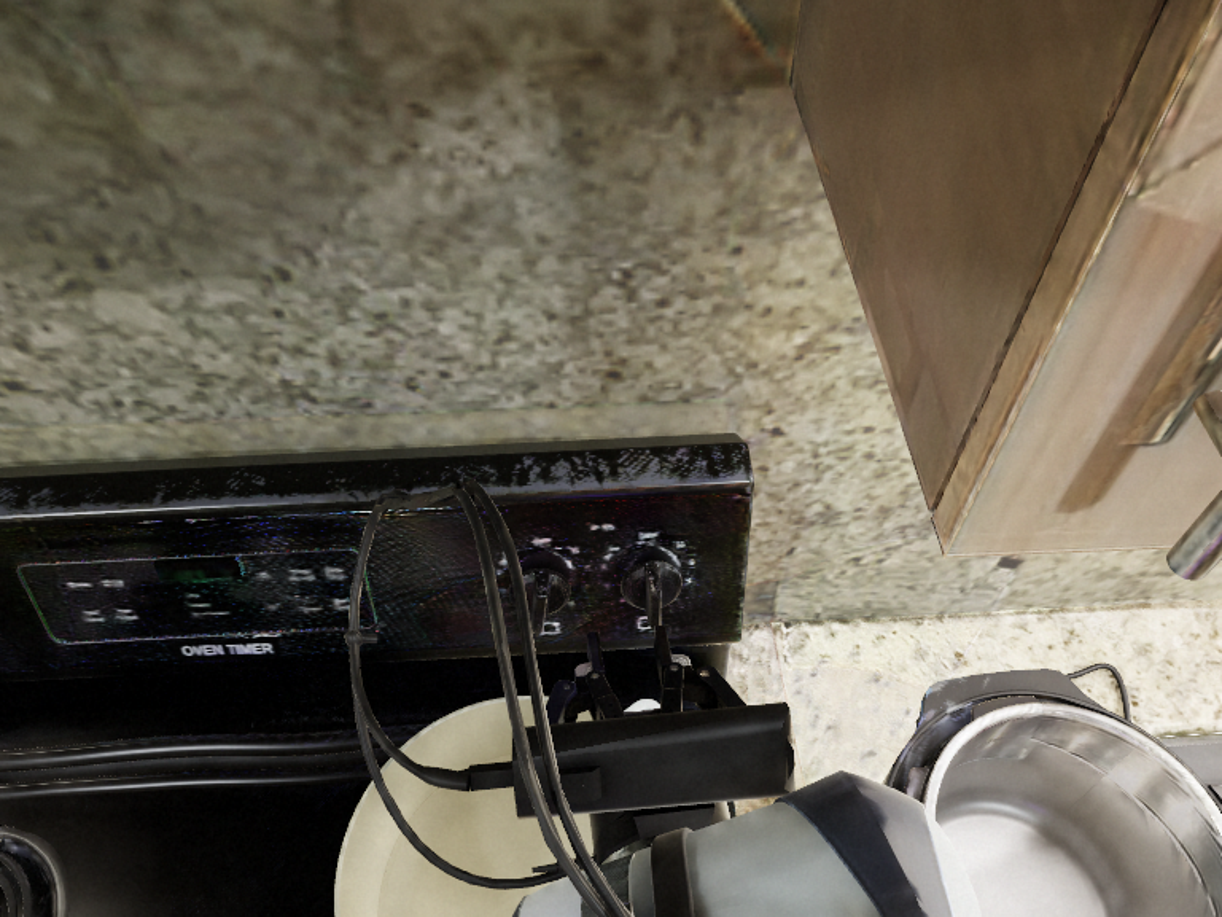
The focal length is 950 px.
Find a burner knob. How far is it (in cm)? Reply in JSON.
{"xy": [651, 588], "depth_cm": 63.6}
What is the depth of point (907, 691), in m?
0.907
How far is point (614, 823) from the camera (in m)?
0.487
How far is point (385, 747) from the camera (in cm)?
46.0
